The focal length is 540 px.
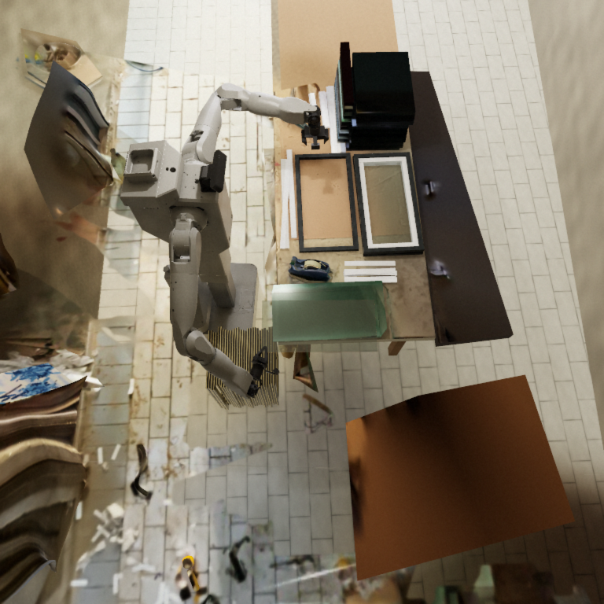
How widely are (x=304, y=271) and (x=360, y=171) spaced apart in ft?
2.266

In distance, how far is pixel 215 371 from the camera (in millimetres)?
2341

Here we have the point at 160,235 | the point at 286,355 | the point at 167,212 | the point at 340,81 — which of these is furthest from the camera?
the point at 286,355

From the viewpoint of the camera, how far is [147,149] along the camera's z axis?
6.928 ft

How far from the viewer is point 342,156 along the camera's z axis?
305.9cm

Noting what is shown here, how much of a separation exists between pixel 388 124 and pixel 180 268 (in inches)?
57.19

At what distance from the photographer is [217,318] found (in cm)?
339.7

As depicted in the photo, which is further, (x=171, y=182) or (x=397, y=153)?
(x=397, y=153)

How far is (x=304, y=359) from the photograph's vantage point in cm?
321.5

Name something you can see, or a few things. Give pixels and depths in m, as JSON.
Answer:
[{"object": "glass pane", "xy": [322, 318], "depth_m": 2.669}, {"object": "long white strip", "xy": [286, 175], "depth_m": 3.018}, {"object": "blue tape dispenser", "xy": [307, 272], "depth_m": 2.770}]

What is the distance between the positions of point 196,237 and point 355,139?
4.146 ft

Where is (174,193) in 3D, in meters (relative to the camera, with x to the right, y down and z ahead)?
(-0.505, -0.433, 2.135)

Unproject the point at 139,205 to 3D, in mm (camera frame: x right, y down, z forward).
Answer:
(-651, -386, 2153)

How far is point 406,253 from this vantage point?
9.335 ft

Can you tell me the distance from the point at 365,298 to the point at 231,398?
1047 mm

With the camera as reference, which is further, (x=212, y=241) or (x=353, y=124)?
(x=353, y=124)

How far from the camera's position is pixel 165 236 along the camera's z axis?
8.144ft

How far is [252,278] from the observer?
3498 millimetres
